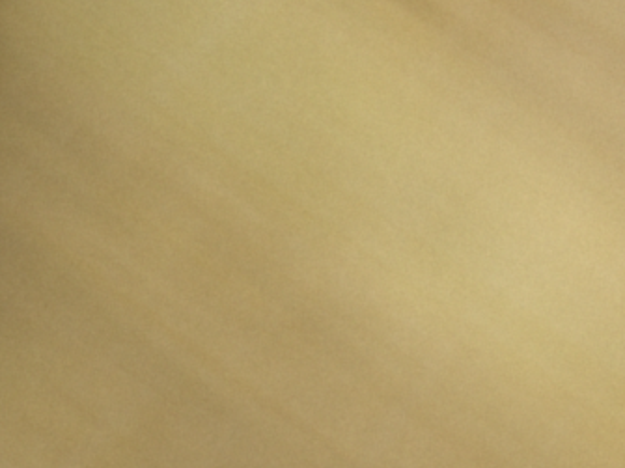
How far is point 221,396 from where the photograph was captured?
0.470 feet

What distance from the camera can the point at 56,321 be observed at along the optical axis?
0.146m

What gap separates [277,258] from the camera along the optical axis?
0.148 metres

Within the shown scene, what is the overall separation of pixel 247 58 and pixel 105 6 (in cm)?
2.3

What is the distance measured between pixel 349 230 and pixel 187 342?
0.027 metres

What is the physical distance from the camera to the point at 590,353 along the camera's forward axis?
14.3cm

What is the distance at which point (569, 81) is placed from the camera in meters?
0.153

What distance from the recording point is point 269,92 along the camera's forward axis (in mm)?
153

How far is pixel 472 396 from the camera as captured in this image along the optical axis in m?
0.142

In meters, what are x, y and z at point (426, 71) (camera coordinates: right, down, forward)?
(0.017, -0.024, 0.153)

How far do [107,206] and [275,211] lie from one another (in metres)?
0.024

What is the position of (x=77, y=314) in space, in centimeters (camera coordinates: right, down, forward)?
(-3.2, 1.1, 14.7)

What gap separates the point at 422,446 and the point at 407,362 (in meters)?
0.011

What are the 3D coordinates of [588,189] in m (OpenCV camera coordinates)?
(0.039, -0.006, 0.149)

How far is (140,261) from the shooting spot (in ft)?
0.486

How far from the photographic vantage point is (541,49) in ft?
0.505
